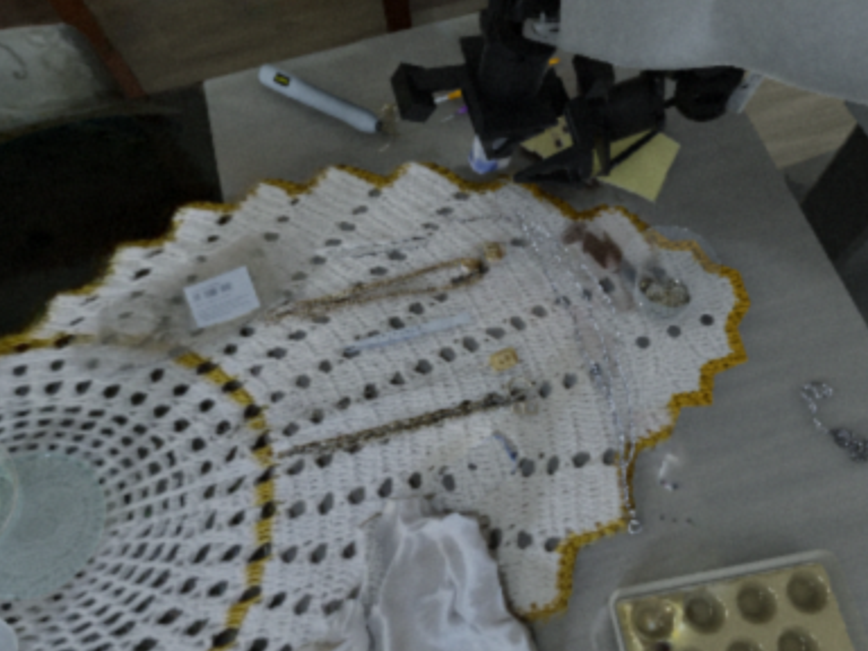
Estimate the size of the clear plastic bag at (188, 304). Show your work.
Physical size ≈ 27.7 cm
Endpoints: (74, 363), (304, 246)
Size in the image = √((304 − 74)² + (363 − 246)²) = 258 px
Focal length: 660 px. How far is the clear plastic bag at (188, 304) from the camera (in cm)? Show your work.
Depth = focal length × physical size ÷ size in the image = 660 × 27.7 ÷ 258 = 70.9 cm
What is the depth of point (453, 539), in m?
0.60
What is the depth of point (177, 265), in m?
0.76
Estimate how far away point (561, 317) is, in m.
0.71
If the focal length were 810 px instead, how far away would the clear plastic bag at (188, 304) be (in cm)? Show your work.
Depth = focal length × physical size ÷ size in the image = 810 × 27.7 ÷ 258 = 87.0 cm
